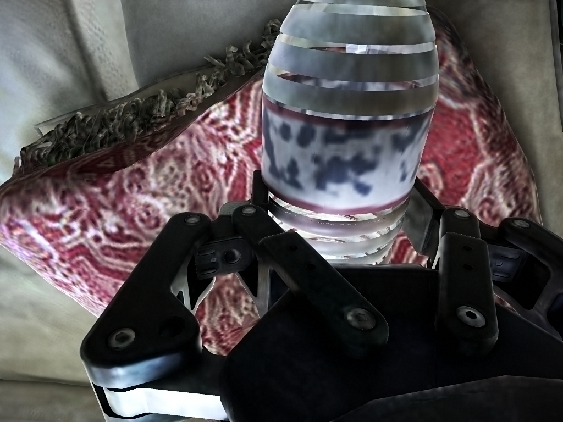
How far away does the spot at 154,134 sit from the point where this was shot?
a) 10.3 centimetres b) 51.2 centimetres c) 29.9 centimetres d) 17.5 centimetres
Answer: c) 29.9 centimetres
closest to cam between the spot at 537,42 and the spot at 426,353?
a) the spot at 537,42 b) the spot at 426,353
Answer: b) the spot at 426,353
what depth is the spot at 345,166 at
a) 1.3 centimetres b) 5.7 centimetres c) 2.8 centimetres d) 11.8 centimetres
Answer: d) 11.8 centimetres
